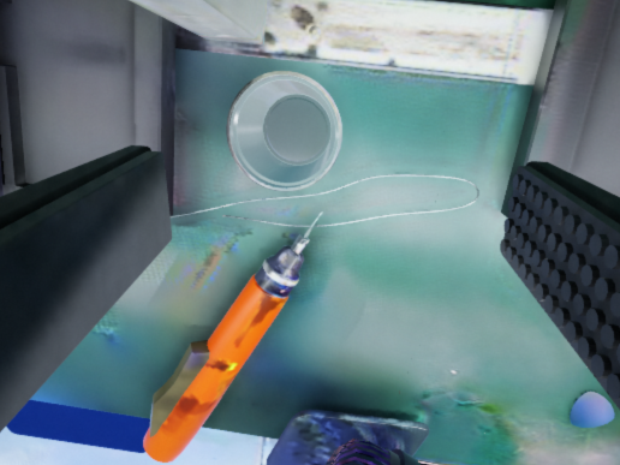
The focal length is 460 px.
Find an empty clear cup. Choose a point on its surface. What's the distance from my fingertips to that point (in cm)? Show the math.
Where the fingertips would meet: pixel (336, 187), depth ~ 11.1 cm
Empty clear cup: pixel (273, 123), depth ~ 30.5 cm
Ahead = object depth - fingertip depth = 30.5 - 11.1 = 19.4 cm
Right of the fingertips ~ -3.8 cm
Down from the fingertips ~ -6.6 cm
Total distance = sqrt(ahead**2 + right**2 + down**2) = sqrt(19.4**2 + (-3.8)**2 + (-6.6)**2) = 20.8 cm
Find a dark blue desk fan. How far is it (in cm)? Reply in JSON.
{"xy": [357, 455], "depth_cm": 27.4}
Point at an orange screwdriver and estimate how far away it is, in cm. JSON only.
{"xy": [184, 419], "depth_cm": 33.9}
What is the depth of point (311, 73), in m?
0.296
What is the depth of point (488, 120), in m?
0.294
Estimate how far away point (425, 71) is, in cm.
28.9
